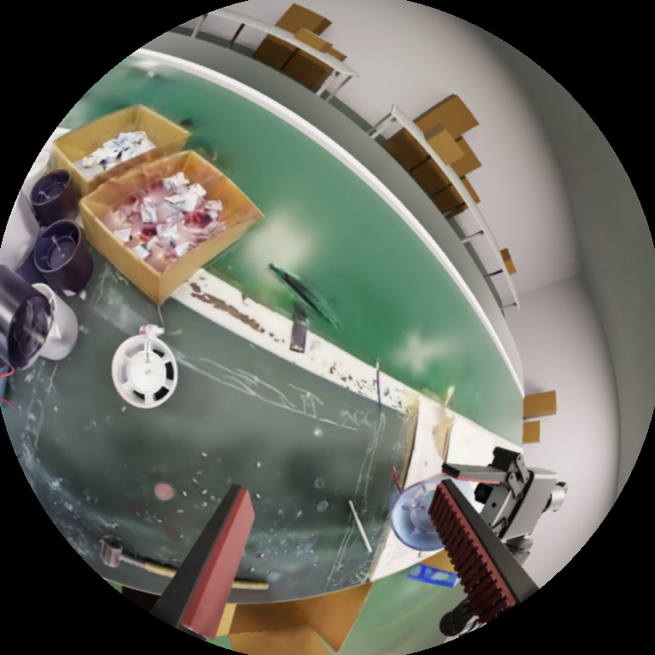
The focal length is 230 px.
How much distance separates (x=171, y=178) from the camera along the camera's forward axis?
195mm

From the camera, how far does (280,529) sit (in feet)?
0.66

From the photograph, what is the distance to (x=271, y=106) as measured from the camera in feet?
1.29

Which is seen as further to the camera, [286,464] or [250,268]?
[250,268]

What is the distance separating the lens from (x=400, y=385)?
0.40m

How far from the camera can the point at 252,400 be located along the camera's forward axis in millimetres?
236

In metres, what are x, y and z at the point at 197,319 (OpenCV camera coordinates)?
(-0.138, -0.009, 0.219)

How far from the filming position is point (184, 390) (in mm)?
194

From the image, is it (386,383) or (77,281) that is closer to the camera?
(77,281)

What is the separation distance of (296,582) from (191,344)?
0.35 meters

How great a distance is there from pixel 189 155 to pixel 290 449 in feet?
1.29

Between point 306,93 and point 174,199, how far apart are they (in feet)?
2.61

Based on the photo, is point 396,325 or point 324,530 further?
point 396,325

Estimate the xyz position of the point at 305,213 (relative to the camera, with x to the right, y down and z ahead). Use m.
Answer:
(-0.039, -0.205, 0.383)

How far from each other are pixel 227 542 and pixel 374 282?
453mm

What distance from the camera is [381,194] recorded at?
584 millimetres

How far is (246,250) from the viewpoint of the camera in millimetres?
295
